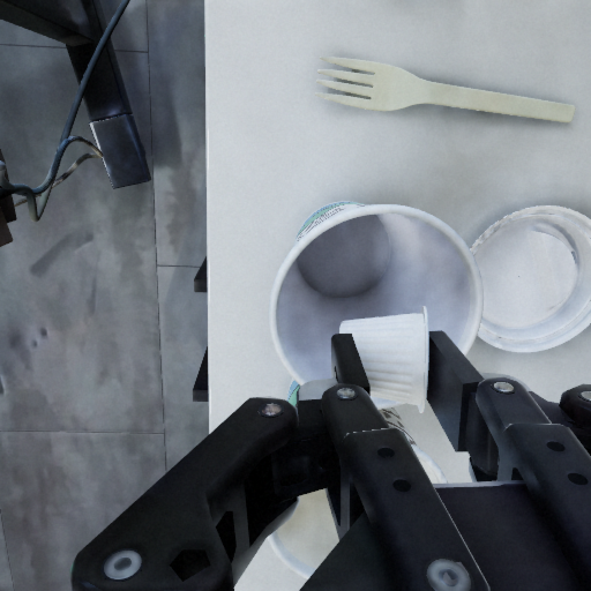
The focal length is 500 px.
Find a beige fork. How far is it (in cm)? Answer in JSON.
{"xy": [399, 84], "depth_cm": 28.0}
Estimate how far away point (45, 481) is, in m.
1.378
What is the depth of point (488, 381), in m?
0.126
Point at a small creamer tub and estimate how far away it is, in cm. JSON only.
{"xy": [405, 344], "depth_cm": 15.9}
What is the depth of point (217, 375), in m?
0.337
